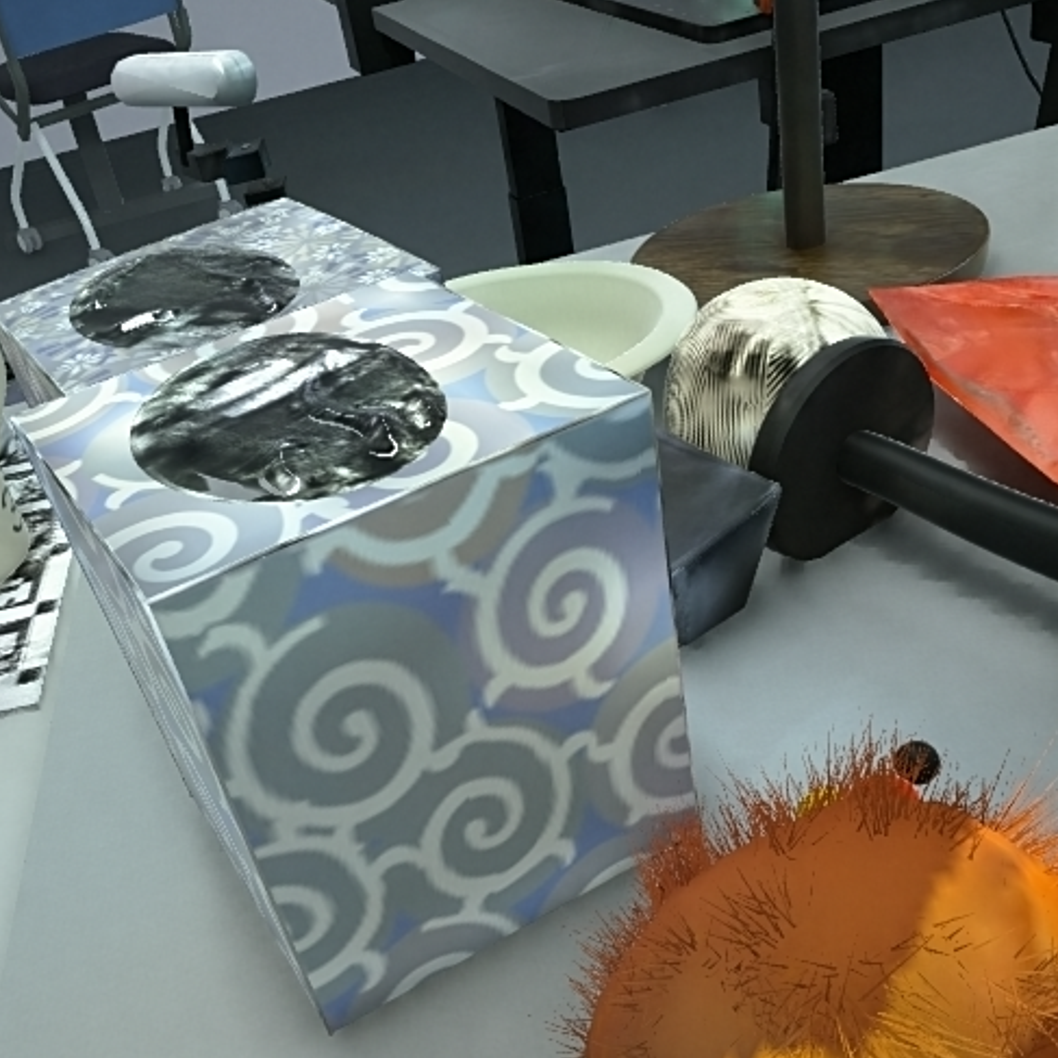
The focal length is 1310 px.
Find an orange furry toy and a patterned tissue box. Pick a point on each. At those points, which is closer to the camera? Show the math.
Orange furry toy: pixel (833, 954), depth ~ 21.1 cm
Patterned tissue box: pixel (496, 568), depth ~ 27.4 cm
Compare the depths: 21.1 < 27.4
Closer: orange furry toy
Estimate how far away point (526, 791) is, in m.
0.31
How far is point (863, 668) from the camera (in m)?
0.39
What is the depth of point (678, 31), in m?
0.97
